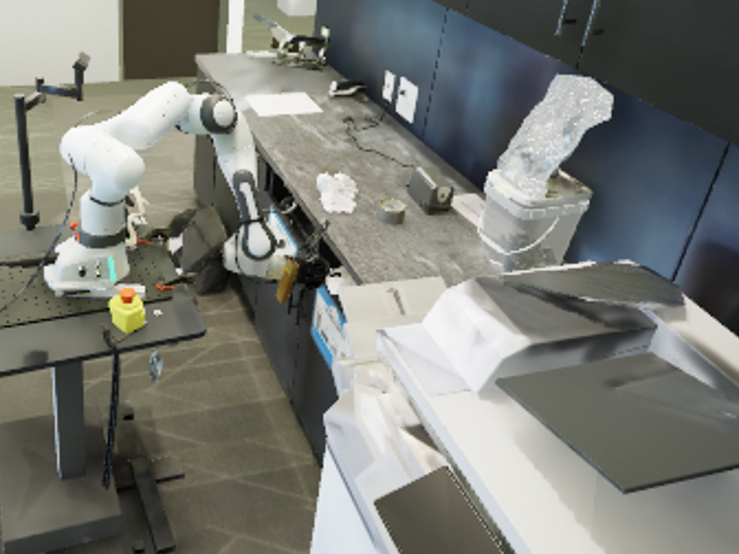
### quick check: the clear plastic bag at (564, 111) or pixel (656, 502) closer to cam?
pixel (656, 502)

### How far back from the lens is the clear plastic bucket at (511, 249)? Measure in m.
roughly 2.06 m

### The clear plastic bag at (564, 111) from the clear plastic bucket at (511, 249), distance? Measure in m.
roughly 0.39 m

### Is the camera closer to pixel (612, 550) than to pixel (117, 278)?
yes

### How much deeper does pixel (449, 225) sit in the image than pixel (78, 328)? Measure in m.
roughly 0.63 m

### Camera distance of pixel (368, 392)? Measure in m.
roughly 1.57 m

